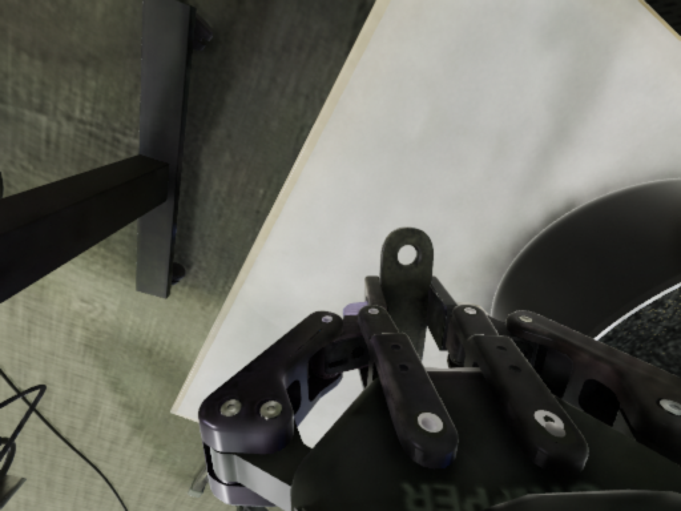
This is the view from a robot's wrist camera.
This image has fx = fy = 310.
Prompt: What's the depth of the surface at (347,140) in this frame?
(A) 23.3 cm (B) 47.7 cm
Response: (A)

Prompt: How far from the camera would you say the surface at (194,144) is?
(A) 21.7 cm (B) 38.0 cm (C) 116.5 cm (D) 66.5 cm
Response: (D)

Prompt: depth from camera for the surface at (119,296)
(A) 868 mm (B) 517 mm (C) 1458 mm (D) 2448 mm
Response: (A)

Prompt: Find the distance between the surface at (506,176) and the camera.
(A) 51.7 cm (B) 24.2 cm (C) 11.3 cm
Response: (B)

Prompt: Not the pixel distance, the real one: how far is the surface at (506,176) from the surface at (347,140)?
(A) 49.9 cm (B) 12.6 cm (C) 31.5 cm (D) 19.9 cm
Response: (B)

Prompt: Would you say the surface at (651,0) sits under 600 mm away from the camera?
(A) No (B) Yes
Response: (B)

